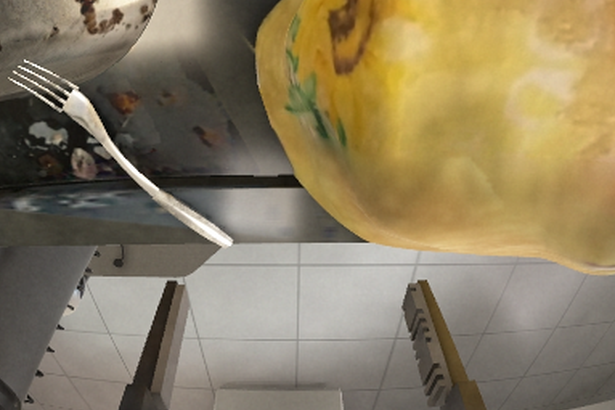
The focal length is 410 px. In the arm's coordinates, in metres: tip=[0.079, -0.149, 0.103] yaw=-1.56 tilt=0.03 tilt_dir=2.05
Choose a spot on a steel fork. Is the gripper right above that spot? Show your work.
Steel fork: pixel (188, 214)
Where the gripper would land: (295, 128)
Offset right in the image ≈ -0.078 m
Offset up in the image ≈ -0.068 m
Image right, in the arm's axes = (cos(yaw), sin(yaw)) = (cos(-1.56), sin(-1.56)) = (0.011, -1.000)
Image up, in the arm's axes = (-sin(yaw), cos(yaw)) = (1.000, 0.011)
Move = offset right × image right + offset up × image up = -0.078 × (0.011, -1.000) + (-0.068) × (1.000, 0.011) = (-0.069, 0.077) m
New position = tip + move = (0.079, -0.149) + (-0.069, 0.077) = (0.010, -0.072) m
Distance to move = √((-0.069)² + 0.077²) = 0.103 m
Lined up (within 0.02 m)? 0.103 ≥ 0.02, so no
